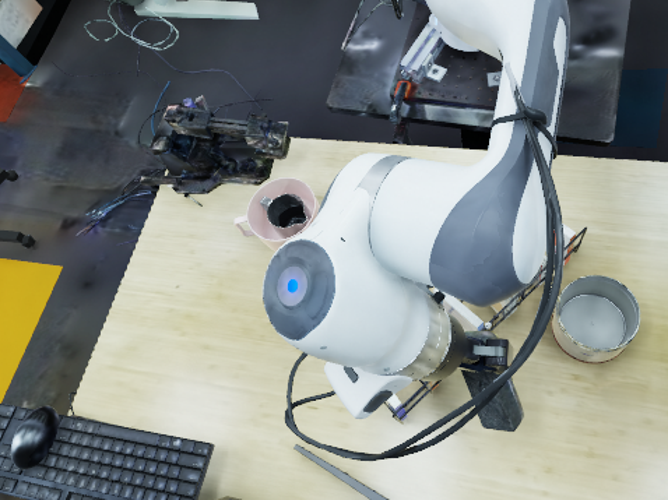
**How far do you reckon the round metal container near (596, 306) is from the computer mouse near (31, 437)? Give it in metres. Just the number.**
0.884

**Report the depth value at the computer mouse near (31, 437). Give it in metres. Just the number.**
0.841

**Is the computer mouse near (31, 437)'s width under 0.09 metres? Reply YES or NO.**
YES

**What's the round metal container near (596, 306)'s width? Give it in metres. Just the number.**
0.114

